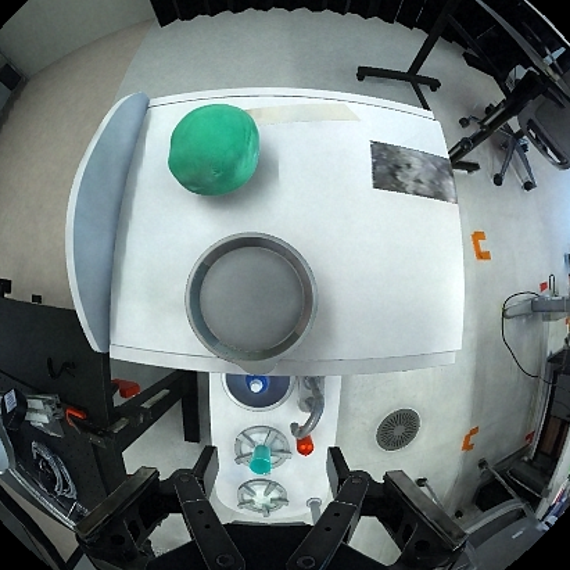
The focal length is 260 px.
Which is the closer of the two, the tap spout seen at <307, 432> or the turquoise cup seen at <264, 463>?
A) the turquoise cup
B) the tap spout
B) the tap spout
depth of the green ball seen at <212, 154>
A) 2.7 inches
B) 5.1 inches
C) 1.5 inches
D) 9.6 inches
B) 5.1 inches
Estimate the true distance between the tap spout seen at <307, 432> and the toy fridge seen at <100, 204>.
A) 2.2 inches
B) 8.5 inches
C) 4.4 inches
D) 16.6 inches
D) 16.6 inches
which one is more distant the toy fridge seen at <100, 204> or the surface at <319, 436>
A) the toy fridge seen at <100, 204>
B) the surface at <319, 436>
B) the surface at <319, 436>
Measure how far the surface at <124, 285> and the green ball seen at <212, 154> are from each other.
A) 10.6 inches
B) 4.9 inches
B) 4.9 inches
